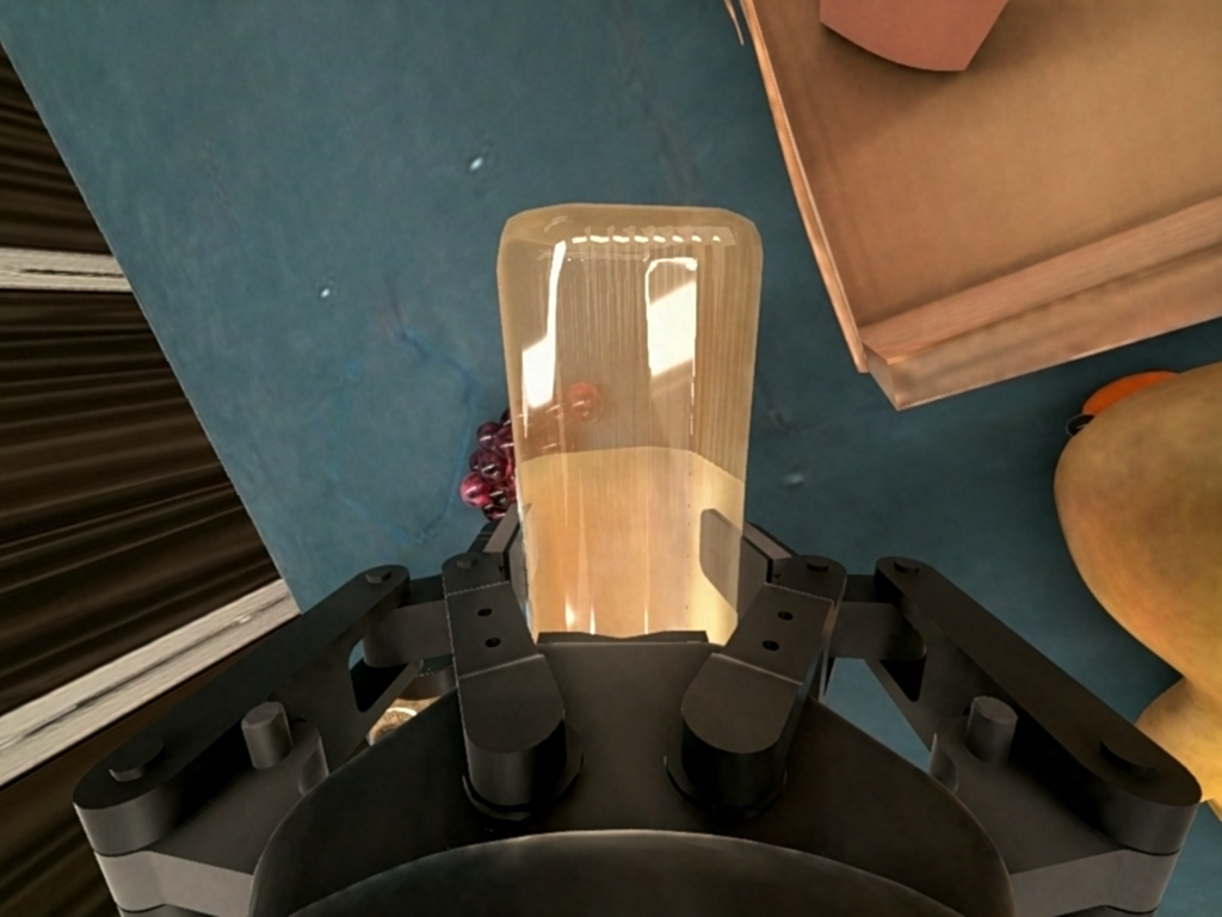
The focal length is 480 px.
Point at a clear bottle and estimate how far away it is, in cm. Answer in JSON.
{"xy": [611, 324], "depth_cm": 9.4}
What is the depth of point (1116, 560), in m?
0.133
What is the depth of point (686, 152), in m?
0.201
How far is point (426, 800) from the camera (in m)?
0.057
